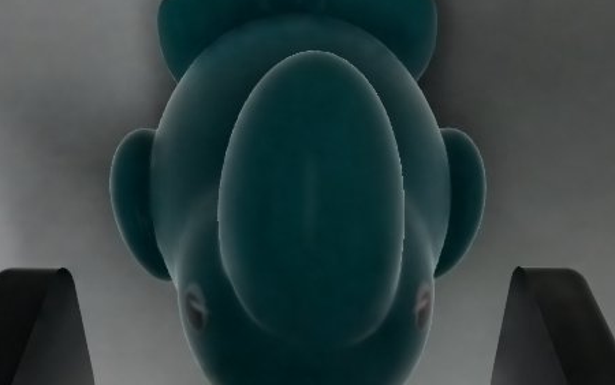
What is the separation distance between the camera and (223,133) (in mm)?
98

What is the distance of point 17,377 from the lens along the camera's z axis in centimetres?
6.7

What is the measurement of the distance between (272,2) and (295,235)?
0.187ft

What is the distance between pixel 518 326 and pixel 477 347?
9.2 centimetres

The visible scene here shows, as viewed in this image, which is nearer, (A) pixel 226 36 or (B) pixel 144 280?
(A) pixel 226 36

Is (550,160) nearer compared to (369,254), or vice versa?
(369,254)

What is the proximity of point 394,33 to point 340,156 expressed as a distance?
0.058 m

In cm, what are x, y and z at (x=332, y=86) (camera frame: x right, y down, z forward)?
(0.2, -0.9, 7.1)

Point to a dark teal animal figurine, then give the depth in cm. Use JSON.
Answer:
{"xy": [261, 161], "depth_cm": 7.1}

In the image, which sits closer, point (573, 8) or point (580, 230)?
point (573, 8)

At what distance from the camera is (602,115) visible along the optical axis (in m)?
0.138

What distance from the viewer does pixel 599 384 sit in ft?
0.215

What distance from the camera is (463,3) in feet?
0.417

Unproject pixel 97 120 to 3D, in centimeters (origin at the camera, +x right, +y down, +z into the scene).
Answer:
(-3.7, -1.3, 13.9)

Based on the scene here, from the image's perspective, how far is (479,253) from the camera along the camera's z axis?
0.155m

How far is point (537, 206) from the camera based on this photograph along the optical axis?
0.149 m

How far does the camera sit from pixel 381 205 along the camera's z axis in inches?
2.88

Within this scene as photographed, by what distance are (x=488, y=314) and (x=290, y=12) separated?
3.16 inches
